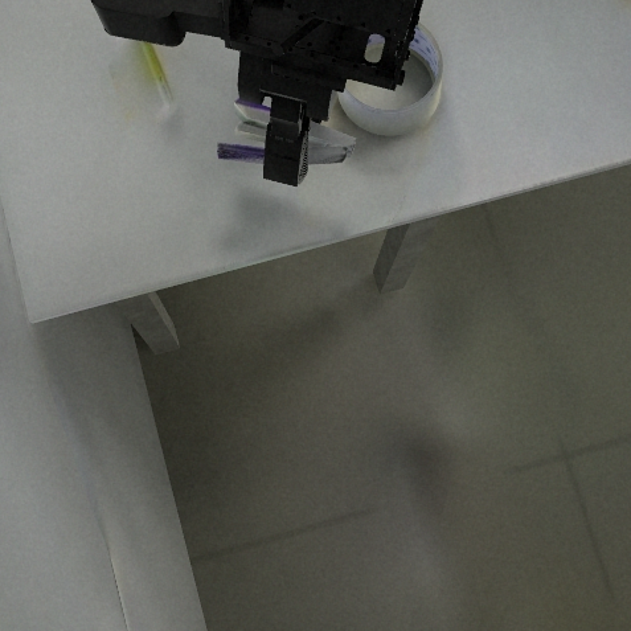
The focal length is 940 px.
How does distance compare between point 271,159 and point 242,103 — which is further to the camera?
point 242,103

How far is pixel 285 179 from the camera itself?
650 millimetres

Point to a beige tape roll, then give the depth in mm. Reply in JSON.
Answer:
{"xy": [413, 113], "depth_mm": 742}

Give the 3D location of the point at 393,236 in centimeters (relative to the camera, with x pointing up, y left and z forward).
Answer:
(10.8, -10.5, 128.1)

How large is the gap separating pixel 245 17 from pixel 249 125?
186 mm

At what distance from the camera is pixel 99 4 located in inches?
19.77

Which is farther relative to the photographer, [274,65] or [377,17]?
[274,65]

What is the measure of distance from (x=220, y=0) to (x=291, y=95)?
7.9cm

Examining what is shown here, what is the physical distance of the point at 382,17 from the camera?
445 mm

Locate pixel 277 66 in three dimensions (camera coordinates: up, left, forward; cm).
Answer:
(13.7, 2.1, 52.1)

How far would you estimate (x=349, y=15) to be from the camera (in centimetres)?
44.6

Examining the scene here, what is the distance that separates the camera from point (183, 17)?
1.652 ft

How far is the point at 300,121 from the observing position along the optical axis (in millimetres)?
594

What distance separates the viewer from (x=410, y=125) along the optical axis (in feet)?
2.50

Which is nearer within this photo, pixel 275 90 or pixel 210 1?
pixel 210 1

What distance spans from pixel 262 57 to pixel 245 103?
0.18 m

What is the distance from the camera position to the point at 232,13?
494 mm

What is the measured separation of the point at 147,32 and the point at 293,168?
6.00 inches
